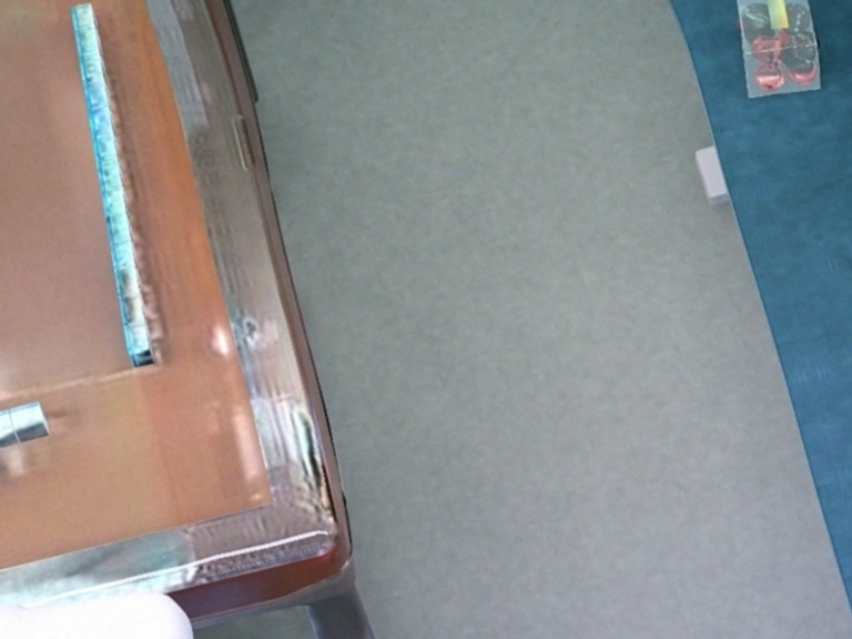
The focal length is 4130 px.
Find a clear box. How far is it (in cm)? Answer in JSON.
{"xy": [769, 60], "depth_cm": 443.1}
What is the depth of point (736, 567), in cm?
508.2
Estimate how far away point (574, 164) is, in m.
5.322
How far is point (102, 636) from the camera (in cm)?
374.3
